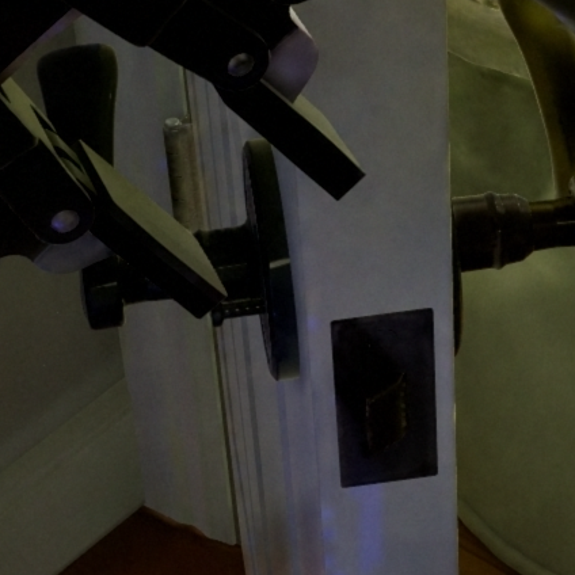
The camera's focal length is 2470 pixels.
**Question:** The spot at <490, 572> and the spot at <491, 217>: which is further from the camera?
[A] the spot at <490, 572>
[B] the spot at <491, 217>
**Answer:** [A] the spot at <490, 572>

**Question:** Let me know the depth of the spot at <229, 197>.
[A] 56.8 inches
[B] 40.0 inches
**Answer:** [B] 40.0 inches

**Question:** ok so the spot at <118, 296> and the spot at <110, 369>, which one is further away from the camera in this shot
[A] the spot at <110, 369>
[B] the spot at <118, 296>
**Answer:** [A] the spot at <110, 369>

